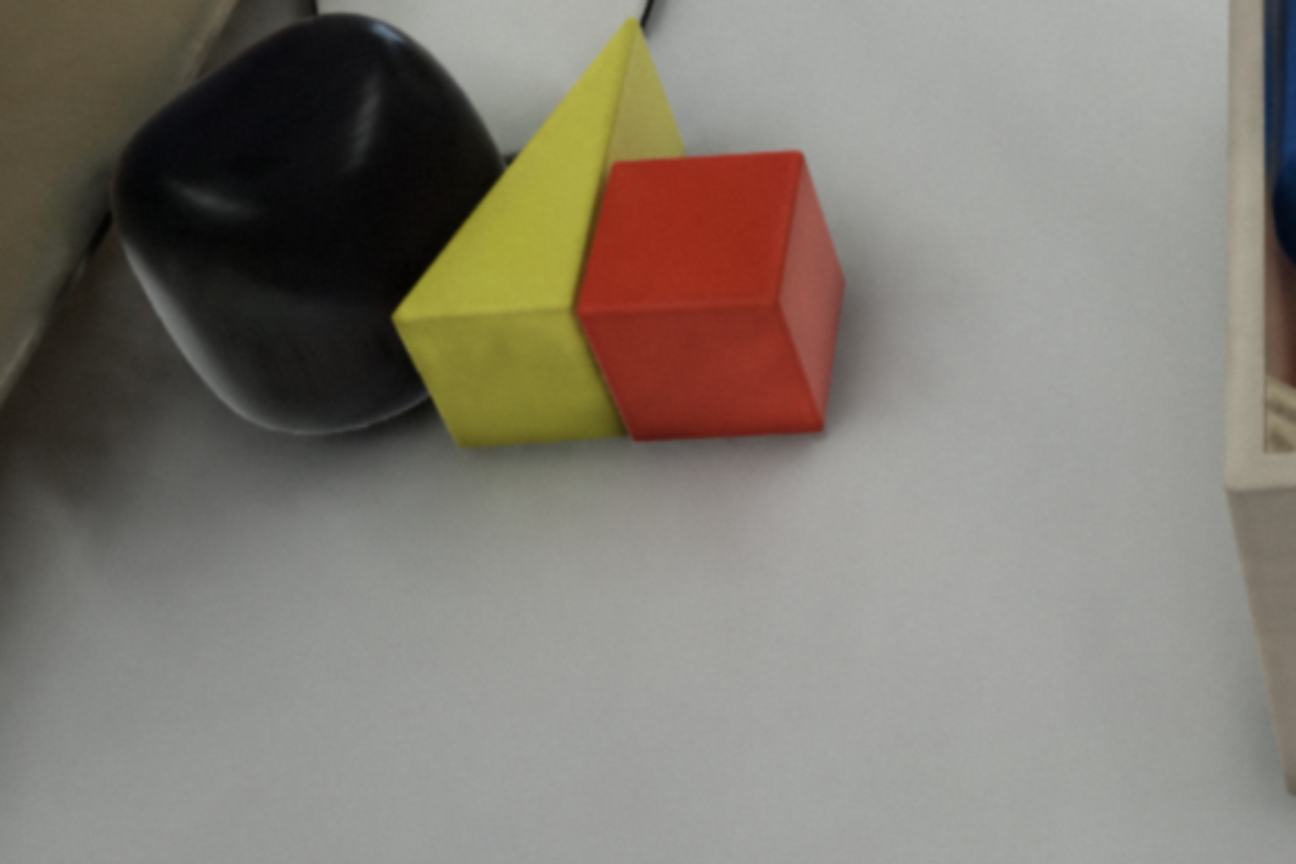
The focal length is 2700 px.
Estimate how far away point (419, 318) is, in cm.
37.2
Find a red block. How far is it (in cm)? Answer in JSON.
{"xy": [665, 289], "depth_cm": 36.8}
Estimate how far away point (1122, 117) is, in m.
0.418
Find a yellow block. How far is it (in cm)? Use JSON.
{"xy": [477, 330], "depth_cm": 37.3}
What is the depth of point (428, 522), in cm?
38.5
